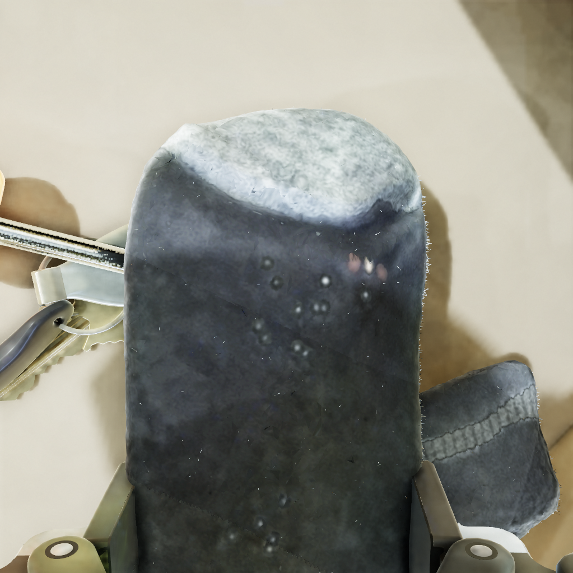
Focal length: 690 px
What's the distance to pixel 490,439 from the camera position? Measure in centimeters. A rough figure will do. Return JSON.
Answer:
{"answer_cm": 20}
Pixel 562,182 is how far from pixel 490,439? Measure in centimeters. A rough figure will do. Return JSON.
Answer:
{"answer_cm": 10}
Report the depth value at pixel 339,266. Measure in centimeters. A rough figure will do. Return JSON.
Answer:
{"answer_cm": 15}
